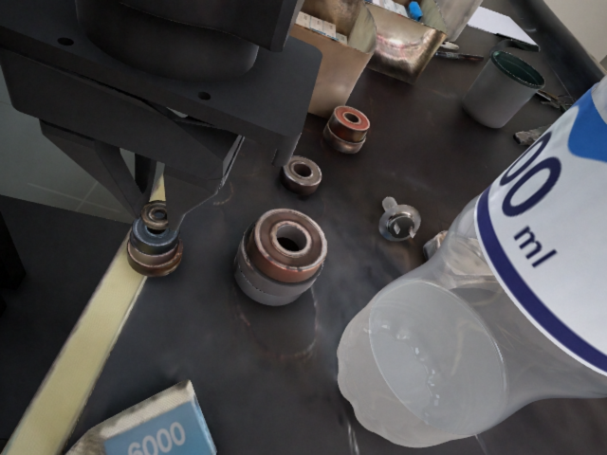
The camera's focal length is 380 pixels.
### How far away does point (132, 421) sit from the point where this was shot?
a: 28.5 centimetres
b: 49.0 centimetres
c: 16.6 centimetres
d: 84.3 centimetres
c

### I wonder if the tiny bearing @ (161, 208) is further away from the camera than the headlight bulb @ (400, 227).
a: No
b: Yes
a

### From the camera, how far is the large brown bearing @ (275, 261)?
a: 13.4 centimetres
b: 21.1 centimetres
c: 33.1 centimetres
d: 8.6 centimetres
b

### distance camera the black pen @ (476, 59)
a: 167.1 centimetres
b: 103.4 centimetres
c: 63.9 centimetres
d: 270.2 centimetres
c

